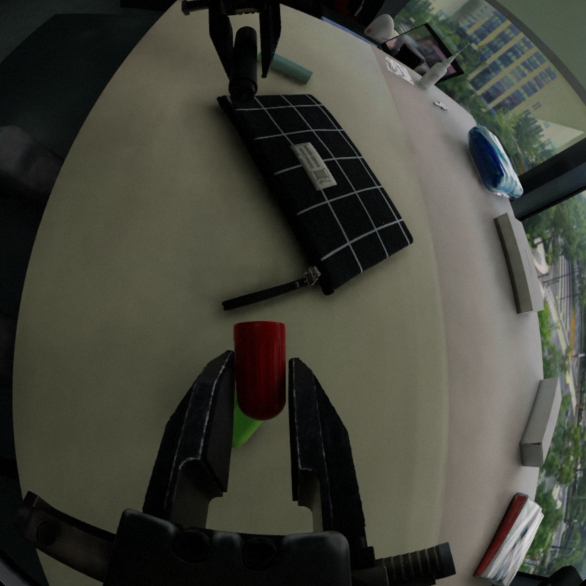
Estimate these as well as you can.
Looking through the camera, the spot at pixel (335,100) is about 323 mm away.
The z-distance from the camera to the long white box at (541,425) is 334 mm.
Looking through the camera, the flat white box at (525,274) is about 397 mm away.
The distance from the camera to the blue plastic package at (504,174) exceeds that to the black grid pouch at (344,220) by 192 mm.
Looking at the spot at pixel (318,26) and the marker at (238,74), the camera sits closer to the marker at (238,74).
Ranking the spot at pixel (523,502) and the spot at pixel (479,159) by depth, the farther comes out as the spot at pixel (479,159).
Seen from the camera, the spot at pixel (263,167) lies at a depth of 224 mm.
